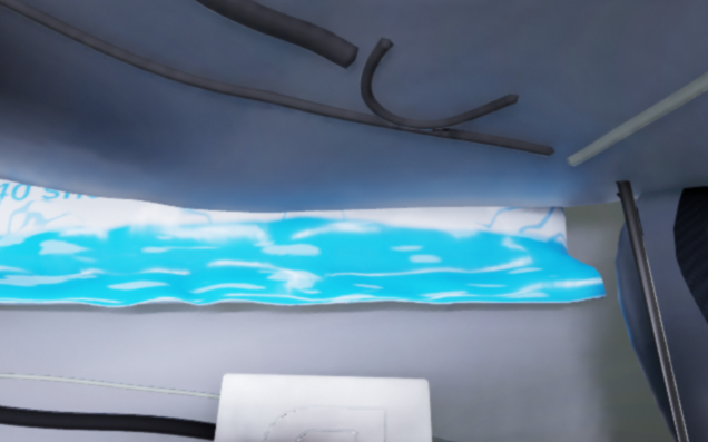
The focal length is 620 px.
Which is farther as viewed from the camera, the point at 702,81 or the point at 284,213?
the point at 284,213

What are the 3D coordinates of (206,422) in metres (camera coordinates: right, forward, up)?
(-0.045, 0.190, -0.062)

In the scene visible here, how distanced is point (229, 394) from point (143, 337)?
64 mm

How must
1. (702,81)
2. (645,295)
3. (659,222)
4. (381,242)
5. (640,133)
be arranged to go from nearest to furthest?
1. (702,81)
2. (640,133)
3. (645,295)
4. (659,222)
5. (381,242)

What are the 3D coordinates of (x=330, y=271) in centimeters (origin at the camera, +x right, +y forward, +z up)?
(-0.8, 20.1, -1.6)

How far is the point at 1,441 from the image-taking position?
0.18 m

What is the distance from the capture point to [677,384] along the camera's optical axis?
0.15m

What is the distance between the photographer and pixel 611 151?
144 millimetres

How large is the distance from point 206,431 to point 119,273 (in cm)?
5.7

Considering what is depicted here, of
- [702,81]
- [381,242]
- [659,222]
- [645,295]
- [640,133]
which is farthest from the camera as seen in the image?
[381,242]

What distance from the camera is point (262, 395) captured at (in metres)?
0.15

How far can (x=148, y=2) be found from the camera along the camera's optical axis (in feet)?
0.38

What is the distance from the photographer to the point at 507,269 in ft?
0.66

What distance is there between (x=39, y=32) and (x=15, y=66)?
0.02m

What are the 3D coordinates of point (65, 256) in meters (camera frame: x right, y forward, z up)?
(-0.091, 0.196, -0.011)

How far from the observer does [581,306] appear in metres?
0.21

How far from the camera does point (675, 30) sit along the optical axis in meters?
0.10

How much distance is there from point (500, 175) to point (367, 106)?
5.0 centimetres

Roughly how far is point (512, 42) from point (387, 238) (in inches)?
3.82

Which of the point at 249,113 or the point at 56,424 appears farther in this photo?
the point at 56,424

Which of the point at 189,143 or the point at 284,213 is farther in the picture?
the point at 284,213

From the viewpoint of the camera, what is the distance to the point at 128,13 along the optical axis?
12.1cm

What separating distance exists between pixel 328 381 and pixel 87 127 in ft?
0.29
